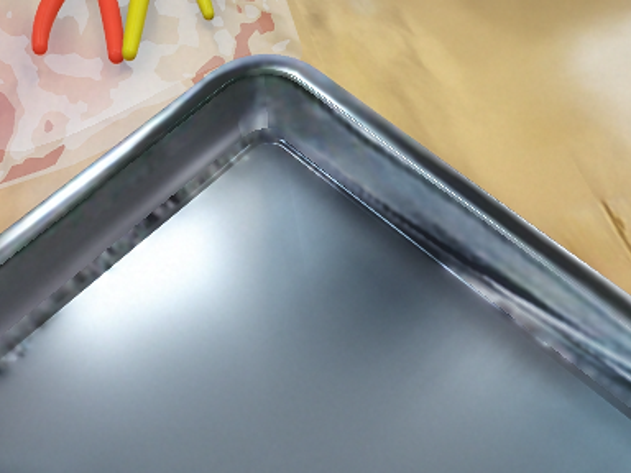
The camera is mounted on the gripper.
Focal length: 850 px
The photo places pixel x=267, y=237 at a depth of 430 mm.
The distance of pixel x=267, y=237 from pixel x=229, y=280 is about 30 mm.
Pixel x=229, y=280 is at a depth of 418 mm.
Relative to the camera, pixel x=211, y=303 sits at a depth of 411 mm.
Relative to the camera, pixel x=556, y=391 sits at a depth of 388 mm.
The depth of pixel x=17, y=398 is 388 mm.
